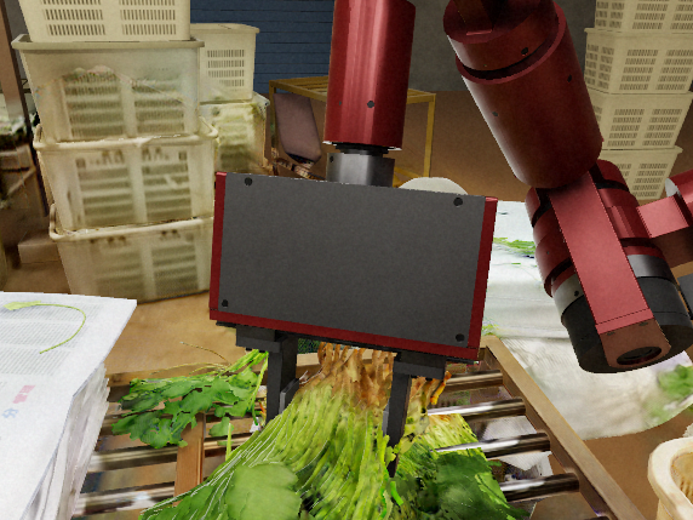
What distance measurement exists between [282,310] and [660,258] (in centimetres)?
26.5

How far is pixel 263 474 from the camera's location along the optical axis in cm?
25.6

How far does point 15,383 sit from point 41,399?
1.46 inches

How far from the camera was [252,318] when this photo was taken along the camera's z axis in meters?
0.318

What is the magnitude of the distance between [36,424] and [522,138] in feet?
1.388

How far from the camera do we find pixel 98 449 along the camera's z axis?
169.8 cm

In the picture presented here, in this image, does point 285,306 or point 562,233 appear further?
point 562,233

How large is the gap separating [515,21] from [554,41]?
0.032m

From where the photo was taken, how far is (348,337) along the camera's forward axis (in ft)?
1.006

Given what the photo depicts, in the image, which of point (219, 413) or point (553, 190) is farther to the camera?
point (219, 413)

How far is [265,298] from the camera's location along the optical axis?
315 millimetres

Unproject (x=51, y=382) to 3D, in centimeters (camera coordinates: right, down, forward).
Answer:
(-25.8, 10.7, 50.6)

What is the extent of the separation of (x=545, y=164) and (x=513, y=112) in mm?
56

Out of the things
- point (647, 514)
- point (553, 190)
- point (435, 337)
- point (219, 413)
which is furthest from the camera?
point (647, 514)

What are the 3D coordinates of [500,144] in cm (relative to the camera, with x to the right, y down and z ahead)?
(10.3, -7.7, 38.5)

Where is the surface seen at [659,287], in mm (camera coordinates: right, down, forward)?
(206, 18, 378)

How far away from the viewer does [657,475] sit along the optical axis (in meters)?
0.716

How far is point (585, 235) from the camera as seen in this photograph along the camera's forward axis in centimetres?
38.8

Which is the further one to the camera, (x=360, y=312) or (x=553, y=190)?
(x=553, y=190)

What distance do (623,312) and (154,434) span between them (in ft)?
1.612

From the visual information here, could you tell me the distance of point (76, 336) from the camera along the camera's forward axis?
584 millimetres

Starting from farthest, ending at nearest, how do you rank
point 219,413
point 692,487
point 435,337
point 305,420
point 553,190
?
1. point 692,487
2. point 219,413
3. point 553,190
4. point 305,420
5. point 435,337

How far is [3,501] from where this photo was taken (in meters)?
0.389
